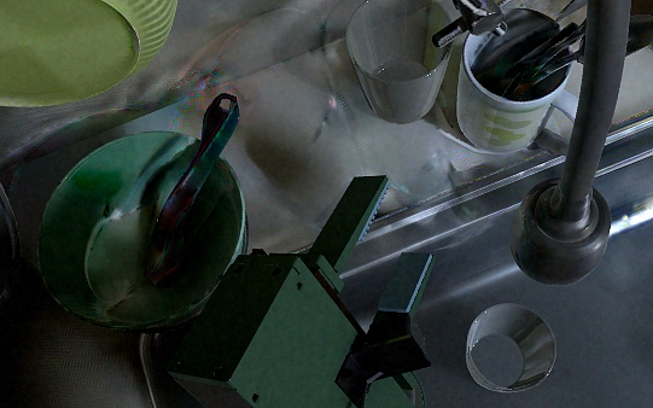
Can you measure the silver tap handle at (478, 10) to the spot at pixel (577, 179)?

11.5 cm

camera to the spot at pixel (99, 85) distance pls

38.1 cm

Would the dark utensil at (168, 244) be farther from the viewpoint than the silver tap handle at (478, 10)? Answer yes or no.

yes

